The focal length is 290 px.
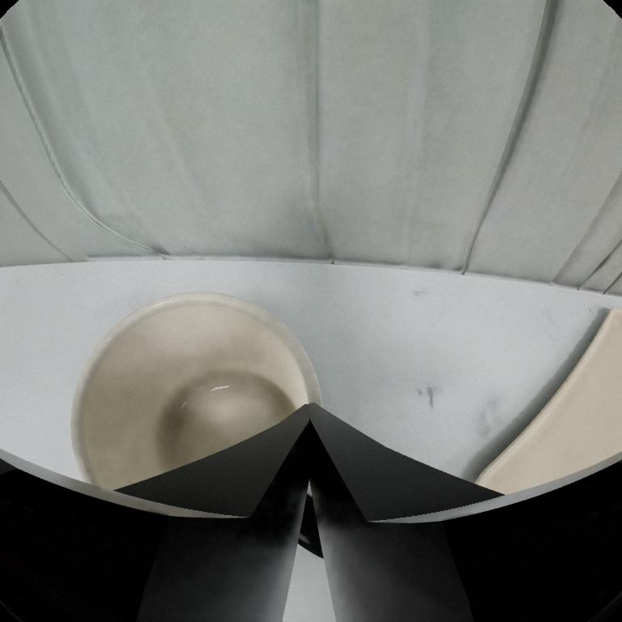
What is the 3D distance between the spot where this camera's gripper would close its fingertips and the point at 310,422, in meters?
0.02

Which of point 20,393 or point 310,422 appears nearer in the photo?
point 310,422

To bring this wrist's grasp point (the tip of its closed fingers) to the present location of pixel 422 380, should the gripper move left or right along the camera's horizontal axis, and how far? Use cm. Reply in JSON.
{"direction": "right", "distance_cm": 7.3}

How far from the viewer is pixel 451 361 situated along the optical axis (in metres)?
0.18

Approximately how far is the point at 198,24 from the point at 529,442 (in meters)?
0.31

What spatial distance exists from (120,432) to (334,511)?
0.374 ft

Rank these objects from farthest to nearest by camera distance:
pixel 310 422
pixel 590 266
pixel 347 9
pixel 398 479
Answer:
pixel 590 266, pixel 347 9, pixel 310 422, pixel 398 479

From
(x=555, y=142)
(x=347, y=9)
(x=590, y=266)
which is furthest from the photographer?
(x=590, y=266)

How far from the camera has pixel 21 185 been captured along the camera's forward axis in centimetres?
15.3

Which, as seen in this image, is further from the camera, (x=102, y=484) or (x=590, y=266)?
(x=590, y=266)

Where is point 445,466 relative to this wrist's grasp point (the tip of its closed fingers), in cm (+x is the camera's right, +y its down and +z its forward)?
(8.1, 6.1, 6.7)

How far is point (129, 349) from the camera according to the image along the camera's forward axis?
0.11 m

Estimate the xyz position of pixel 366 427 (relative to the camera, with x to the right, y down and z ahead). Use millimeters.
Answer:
(33, 69, 163)

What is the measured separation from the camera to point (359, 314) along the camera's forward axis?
206mm

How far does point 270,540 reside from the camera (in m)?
0.03

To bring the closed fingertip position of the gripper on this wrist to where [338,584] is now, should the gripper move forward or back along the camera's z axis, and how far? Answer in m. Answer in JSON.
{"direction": "back", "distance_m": 0.047}

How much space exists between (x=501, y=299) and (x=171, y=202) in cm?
27.3

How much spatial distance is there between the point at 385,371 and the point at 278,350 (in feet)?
0.31

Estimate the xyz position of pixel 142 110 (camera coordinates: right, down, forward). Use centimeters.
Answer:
(-10.1, -11.9, 12.6)

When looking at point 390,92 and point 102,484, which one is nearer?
point 102,484

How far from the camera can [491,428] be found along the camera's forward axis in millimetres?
158

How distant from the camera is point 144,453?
0.12 meters

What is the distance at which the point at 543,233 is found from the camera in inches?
7.00

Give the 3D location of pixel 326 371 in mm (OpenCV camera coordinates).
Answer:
(10, 38, 183)

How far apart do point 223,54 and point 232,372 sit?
17.7 cm

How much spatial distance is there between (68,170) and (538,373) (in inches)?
15.53

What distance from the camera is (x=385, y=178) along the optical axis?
164 mm
